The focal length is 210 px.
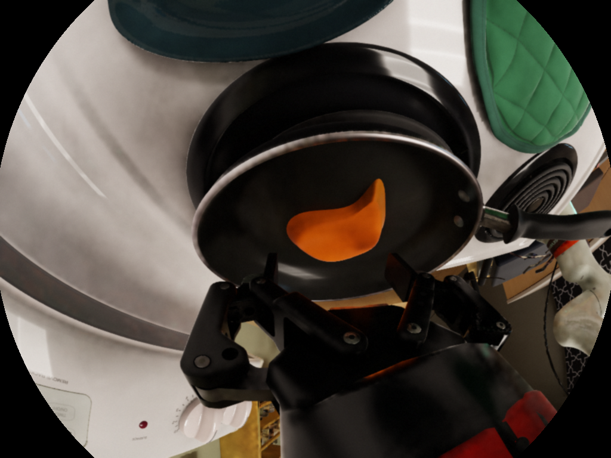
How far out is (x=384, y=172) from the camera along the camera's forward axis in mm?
123

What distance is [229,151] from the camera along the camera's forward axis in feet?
0.433

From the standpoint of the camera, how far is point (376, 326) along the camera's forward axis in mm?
79

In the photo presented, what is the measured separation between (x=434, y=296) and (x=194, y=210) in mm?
192

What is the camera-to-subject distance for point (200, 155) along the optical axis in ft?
0.386

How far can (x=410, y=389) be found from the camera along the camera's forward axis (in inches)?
1.11

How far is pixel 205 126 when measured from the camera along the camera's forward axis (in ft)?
0.336

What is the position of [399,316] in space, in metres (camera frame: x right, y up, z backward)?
(0.042, -0.039, -0.084)

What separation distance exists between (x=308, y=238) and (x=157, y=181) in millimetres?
127

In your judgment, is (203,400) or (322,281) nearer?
(203,400)

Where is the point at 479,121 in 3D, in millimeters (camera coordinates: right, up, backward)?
(117, 72, -98)

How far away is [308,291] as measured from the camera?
232 mm

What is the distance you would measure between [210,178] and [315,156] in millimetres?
85

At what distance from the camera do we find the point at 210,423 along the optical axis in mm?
126

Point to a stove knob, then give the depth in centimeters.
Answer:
(208, 424), 12.5 centimeters

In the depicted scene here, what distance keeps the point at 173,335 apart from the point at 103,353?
0.115 meters

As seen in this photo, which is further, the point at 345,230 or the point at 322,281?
the point at 322,281

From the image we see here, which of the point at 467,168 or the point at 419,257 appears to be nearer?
the point at 467,168
